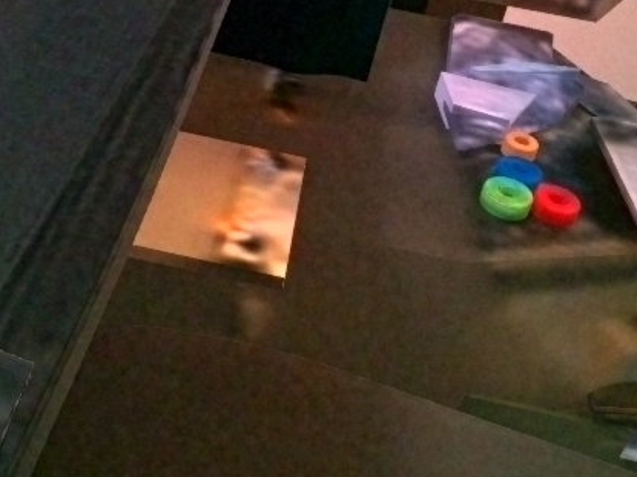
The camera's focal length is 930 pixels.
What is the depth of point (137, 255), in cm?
59.6
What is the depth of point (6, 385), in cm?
16.9
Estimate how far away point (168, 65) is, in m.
0.375
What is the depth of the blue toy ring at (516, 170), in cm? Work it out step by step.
Actual span ≈ 3.5 cm
Opposite edges: (497, 162), (540, 180)
Span in pixels = √((540 − 497)² + (180 − 162)²) = 47 px
Distance = focal length × actual span / span in pixels = 930 × 3.5 / 47 = 69.3 cm
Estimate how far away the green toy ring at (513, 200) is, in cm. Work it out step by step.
Actual span ≈ 3.7 cm
Opposite edges: (483, 187), (529, 210)
Span in pixels = √((529 − 483)² + (210 − 187)²) = 51 px
Distance = focal length × actual span / span in pixels = 930 × 3.7 / 51 = 67.5 cm
